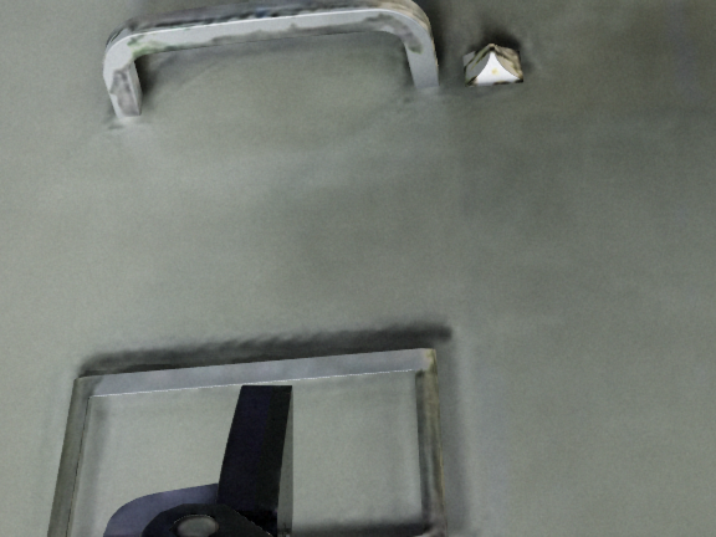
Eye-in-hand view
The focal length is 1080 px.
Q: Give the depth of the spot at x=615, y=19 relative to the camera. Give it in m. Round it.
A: 0.31 m.
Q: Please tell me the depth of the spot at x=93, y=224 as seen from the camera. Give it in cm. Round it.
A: 29 cm.
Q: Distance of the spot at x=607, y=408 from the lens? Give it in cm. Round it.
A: 24 cm.
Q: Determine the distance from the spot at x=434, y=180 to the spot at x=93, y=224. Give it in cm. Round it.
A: 9 cm.
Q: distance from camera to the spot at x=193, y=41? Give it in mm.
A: 293 mm.
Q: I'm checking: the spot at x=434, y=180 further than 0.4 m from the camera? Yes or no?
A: No.
